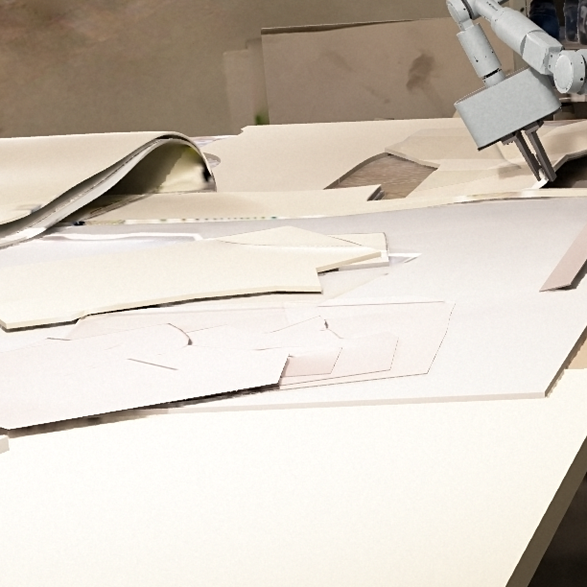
Query: Tell me whether pixel (421, 189) is closer to the camera than pixel (261, 288). Return a boolean.
Result: false
Query: distance from camera to the off-white card template at (122, 368)? Roughly is fine.
Result: 3.5 m.
Query: Estimate how far pixel (244, 353) lies from pixel (401, 341) in the physical scene. Roughly is fine.
Result: Best guess: 0.2 m.
Query: Work out how much farther pixel (455, 207) lies from the camera than pixel (244, 353) does. Roughly is fine.
Result: 0.9 m, approximately.
